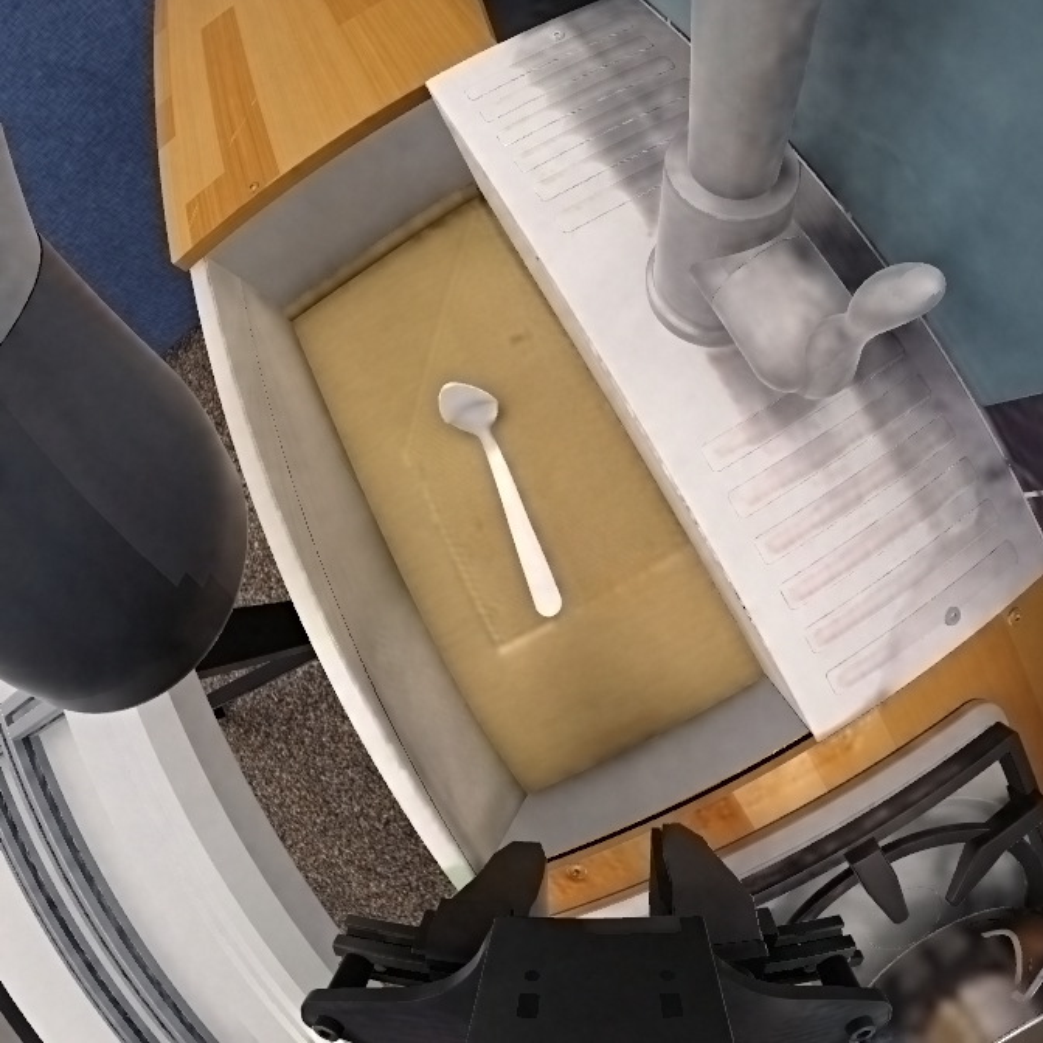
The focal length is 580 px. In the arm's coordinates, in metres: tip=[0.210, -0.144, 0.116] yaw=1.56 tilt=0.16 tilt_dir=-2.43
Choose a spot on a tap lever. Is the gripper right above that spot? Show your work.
Tap lever: pixel (814, 311)
Where the gripper would land: (630, 695)
Gap right in the image ≈ 0.055 m
Gap up in the image ≈ 0.137 m
Image right, in the arm's axes = (cos(yaw), sin(yaw)) = (cos(1.56), sin(1.56)) = (0.011, 1.000)
Image up, in the arm's axes = (-sin(yaw), cos(yaw)) = (-1.000, 0.011)
Move = gap right × image right + gap up × image up = 0.055 × (0.011, 1.000) + 0.137 × (-1.000, 0.011) = (-0.136, 0.057) m
Goal = tip + move = (0.210, -0.144) + (-0.136, 0.057) = (0.074, -0.087) m
Length of the move = √((-0.136)² + 0.057²) = 0.147 m
Lined up (within 0.02 m)? 0.147 ≥ 0.02, so no
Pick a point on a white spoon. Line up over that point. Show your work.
White spoon: pixel (469, 415)
Where the gripper would land: (630, 695)
Gap right in the image ≈ -0.084 m
Gap up in the image ≈ 0.145 m
Image right, in the arm's axes = (cos(yaw), sin(yaw)) = (cos(1.56), sin(1.56)) = (0.011, 1.000)
Image up, in the arm's axes = (-sin(yaw), cos(yaw)) = (-1.000, 0.011)
Move = gap right × image right + gap up × image up = -0.084 × (0.011, 1.000) + 0.145 × (-1.000, 0.011) = (-0.146, -0.082) m
Goal = tip + move = (0.210, -0.144) + (-0.146, -0.082) = (0.064, -0.226) m
Length of the move = √((-0.146)² + (-0.082)²) = 0.167 m
Lined up to begin with (within 0.02 m)? 0.167 ≥ 0.02, so no
